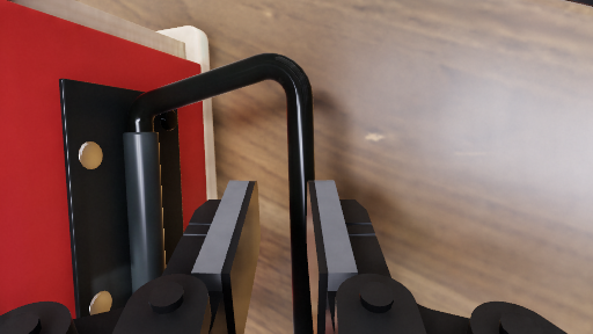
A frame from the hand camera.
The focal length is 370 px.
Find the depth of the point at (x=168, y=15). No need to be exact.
18 cm
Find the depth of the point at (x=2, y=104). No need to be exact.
9 cm
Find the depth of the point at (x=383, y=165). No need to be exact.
15 cm
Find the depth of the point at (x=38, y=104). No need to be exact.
9 cm
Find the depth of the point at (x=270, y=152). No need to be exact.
16 cm
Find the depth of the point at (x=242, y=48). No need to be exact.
17 cm
